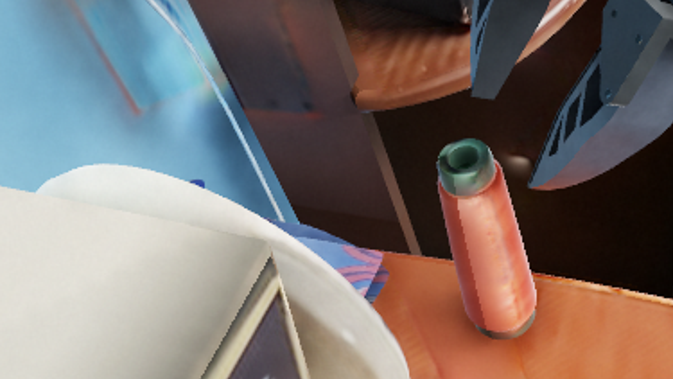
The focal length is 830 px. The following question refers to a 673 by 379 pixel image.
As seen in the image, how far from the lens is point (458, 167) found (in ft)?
1.133

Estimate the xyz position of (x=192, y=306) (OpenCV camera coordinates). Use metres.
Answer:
(-0.022, 0.018, 0.127)

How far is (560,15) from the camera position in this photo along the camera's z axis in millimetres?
671

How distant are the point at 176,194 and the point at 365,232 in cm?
68.4

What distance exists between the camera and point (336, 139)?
737 millimetres

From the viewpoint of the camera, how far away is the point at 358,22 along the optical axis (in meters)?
0.737

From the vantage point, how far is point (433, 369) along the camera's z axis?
0.406m

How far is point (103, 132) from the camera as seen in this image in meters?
0.748

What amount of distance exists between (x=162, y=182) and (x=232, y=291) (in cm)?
4.1

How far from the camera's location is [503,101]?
101.8cm

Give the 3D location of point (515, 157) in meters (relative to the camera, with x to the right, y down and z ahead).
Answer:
(0.237, -0.042, 1.085)

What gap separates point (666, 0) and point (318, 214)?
0.617m

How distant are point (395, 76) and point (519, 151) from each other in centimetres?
44.8

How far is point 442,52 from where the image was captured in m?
0.673

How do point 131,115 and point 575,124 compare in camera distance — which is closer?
point 575,124
